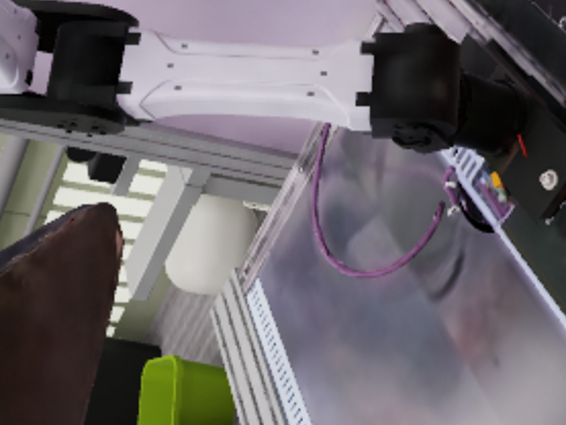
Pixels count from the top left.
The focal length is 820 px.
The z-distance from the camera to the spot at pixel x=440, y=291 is 77.2 cm.
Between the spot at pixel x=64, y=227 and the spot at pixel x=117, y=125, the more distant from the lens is the spot at pixel x=117, y=125.
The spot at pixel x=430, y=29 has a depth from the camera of 61.4 cm.
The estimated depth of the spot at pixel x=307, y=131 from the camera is 105.2 cm.
